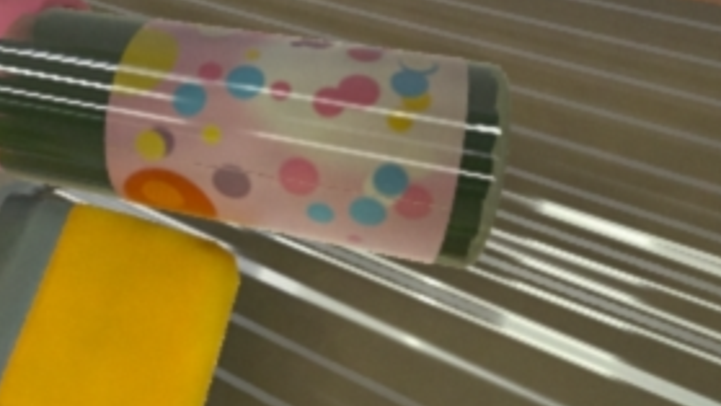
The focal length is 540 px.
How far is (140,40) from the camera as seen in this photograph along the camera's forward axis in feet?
0.299

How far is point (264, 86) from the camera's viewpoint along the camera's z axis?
0.088 meters

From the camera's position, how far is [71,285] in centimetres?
10.8

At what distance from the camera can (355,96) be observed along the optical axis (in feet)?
0.288

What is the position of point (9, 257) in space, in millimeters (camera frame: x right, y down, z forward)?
(-77, 11, 110)

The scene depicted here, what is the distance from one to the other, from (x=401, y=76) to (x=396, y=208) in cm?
2.2

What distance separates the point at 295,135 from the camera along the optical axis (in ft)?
0.286

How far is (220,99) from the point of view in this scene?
88 mm

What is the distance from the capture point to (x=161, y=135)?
89 mm

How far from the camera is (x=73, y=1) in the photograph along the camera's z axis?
107mm

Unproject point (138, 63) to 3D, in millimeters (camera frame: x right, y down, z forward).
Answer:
(-40, -25, 89)

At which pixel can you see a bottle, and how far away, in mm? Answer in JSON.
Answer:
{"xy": [208, 91], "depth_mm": 88}

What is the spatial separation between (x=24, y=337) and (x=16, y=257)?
17 mm
